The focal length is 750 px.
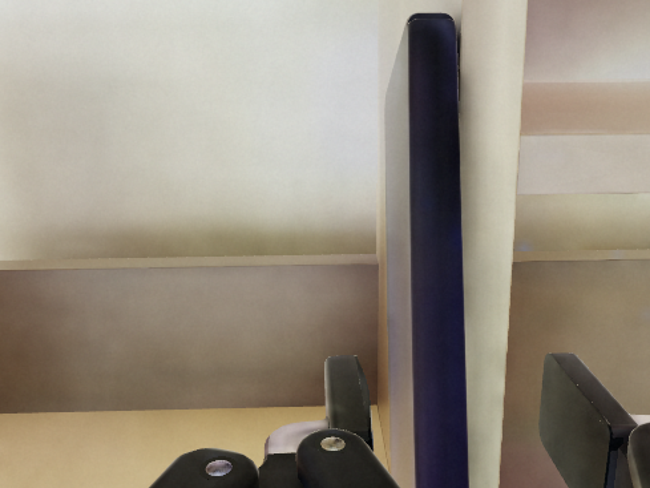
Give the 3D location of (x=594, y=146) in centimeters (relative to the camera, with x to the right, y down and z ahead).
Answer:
(7.3, -2.6, 20.2)

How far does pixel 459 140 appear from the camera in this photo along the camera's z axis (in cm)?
19.0

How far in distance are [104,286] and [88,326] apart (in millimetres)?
28

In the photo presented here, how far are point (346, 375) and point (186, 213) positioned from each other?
35.2 centimetres

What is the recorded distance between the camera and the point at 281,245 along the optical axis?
1.625 ft

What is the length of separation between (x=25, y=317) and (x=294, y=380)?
6.54 inches

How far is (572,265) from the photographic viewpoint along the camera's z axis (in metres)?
0.451

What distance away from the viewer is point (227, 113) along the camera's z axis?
474mm

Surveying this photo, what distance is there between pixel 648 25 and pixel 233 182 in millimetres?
276

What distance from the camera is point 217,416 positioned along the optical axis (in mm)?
461

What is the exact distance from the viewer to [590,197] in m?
0.491

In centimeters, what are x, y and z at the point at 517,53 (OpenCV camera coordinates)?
(4.9, -4.8, 19.3)

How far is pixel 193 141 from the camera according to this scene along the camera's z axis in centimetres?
47.8

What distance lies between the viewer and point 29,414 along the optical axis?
468 millimetres

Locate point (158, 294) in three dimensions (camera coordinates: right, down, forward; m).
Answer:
(-0.099, 0.031, 0.451)

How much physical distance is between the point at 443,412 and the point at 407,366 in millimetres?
19

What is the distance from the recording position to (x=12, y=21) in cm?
45.8
